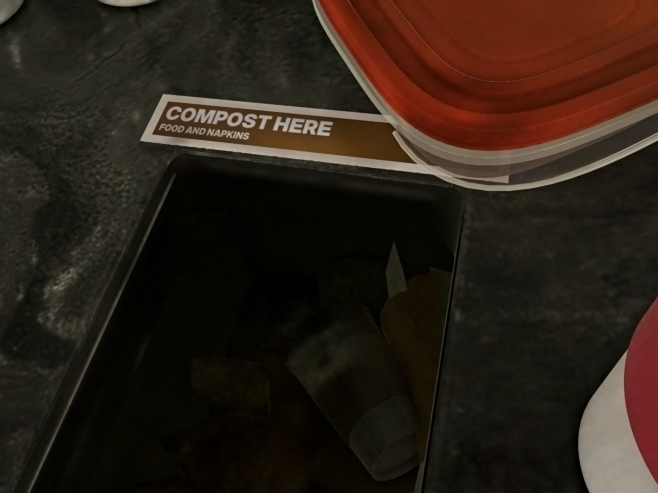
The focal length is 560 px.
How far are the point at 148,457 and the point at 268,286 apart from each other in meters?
0.215

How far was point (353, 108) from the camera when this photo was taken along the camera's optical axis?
27.9 centimetres

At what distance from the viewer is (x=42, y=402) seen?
0.713 ft

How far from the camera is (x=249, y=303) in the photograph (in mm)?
593

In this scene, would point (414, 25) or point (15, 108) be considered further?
point (15, 108)

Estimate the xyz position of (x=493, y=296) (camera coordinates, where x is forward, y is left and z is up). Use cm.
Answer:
(22.1, -6.5, -2.0)

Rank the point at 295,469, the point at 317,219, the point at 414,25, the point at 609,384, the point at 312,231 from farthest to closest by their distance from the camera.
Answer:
the point at 312,231, the point at 295,469, the point at 317,219, the point at 414,25, the point at 609,384

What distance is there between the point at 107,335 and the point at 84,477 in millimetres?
63

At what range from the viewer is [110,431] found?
261mm

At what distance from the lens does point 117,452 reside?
41.1cm

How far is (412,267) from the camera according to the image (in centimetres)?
53.7

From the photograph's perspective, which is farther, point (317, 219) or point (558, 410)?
point (317, 219)

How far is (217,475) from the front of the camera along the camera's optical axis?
0.358m

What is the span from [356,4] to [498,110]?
3.37 inches

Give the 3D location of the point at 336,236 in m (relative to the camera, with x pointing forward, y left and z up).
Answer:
(0.523, -0.007, 0.009)

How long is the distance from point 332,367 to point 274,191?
0.635 feet

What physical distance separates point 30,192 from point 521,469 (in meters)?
0.248

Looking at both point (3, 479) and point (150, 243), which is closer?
point (3, 479)

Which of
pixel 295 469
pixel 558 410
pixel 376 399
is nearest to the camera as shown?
pixel 558 410

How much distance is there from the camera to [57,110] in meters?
0.300

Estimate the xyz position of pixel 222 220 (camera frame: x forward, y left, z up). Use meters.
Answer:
(0.524, 0.100, 0.024)

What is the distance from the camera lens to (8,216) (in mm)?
267

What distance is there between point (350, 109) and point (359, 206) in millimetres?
49
